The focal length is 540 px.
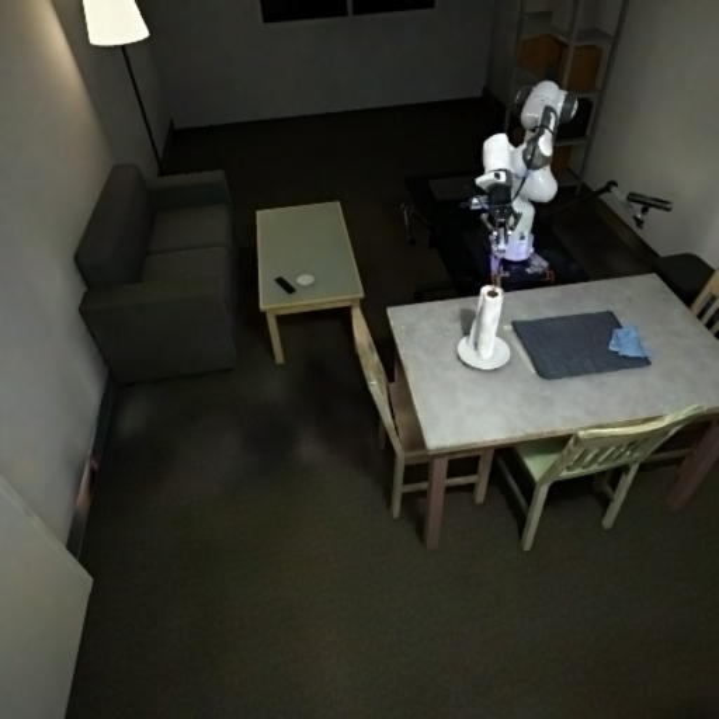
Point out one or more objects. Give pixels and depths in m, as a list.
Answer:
- dark blue placemat (553, 348): 2.065 m
- white paper towel roll (487, 318): 1.893 m
- chair (409, 424): 2.224 m
- blue cloth (625, 337): 2.048 m
- white plate (471, 358): 2.037 m

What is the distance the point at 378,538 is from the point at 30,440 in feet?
4.818

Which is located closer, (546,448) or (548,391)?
(548,391)

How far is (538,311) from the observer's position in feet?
7.342

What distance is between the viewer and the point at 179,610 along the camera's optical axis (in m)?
2.169

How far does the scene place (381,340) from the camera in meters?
3.277

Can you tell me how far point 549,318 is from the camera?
219.3 cm

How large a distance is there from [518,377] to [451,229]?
109.4cm

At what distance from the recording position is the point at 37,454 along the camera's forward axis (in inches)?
84.10

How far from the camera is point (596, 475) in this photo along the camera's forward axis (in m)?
2.310

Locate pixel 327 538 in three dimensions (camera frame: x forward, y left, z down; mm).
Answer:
(2363, 139, 787)

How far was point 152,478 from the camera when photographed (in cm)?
263.2

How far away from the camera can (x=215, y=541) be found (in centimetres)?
237.7

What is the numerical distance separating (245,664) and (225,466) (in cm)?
92.1

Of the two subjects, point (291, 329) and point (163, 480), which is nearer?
point (163, 480)

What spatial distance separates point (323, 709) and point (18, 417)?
1.555m

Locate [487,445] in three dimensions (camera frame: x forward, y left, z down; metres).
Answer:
(1.792, -0.428, 0.288)
